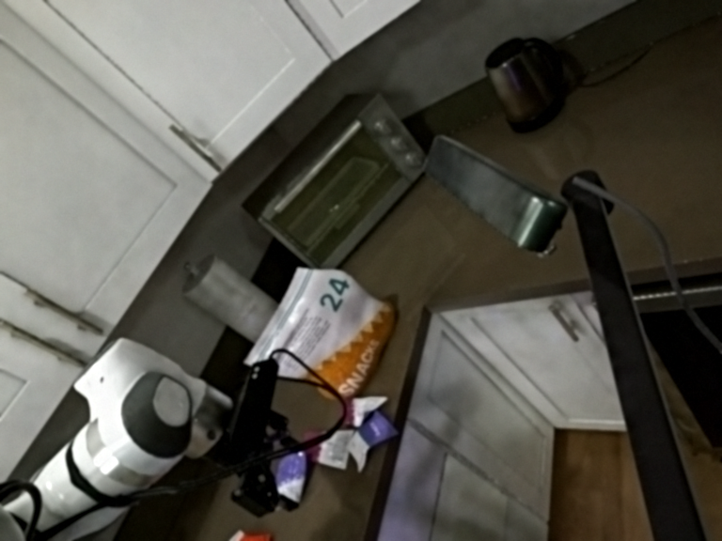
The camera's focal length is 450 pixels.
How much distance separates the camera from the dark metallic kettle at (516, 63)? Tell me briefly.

The depth is 1.049 m.

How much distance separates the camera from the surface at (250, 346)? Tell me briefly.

The depth is 1.358 m.

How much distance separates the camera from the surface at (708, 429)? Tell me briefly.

The depth is 1.149 m.

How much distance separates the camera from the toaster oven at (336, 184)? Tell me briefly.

The depth is 1.241 m.

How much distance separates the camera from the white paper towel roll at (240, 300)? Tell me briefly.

The depth is 1.183 m.

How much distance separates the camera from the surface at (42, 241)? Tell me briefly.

The depth is 0.779 m.

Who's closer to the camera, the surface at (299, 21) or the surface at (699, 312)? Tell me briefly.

The surface at (699, 312) is the nearer one.

